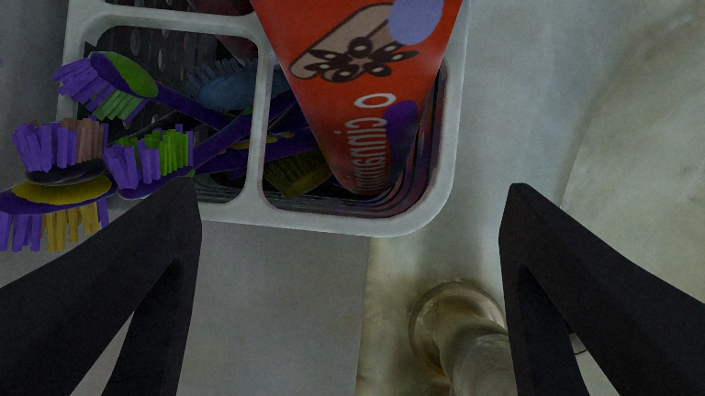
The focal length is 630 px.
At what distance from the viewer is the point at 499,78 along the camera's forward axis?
0.346m

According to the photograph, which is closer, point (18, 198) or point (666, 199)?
point (18, 198)

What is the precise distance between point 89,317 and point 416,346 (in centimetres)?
27.7

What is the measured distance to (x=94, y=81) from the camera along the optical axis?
17.8 centimetres

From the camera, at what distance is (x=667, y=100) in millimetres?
450

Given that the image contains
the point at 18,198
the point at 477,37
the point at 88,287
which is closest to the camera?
the point at 88,287

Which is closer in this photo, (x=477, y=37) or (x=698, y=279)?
(x=477, y=37)

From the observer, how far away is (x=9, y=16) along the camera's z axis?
16.7 cm

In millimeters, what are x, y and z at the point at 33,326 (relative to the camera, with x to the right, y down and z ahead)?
(-32, 13, 64)

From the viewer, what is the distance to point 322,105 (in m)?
0.182

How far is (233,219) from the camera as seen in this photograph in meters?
0.181

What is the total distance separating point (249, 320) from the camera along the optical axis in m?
0.313

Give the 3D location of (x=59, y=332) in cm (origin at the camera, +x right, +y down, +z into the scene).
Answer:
(-3.0, 1.4, 6.5)

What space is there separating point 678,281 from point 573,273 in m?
0.464

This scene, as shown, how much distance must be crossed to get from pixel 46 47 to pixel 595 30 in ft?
0.937

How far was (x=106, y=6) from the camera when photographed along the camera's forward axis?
0.182m

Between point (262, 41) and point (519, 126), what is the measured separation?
202mm
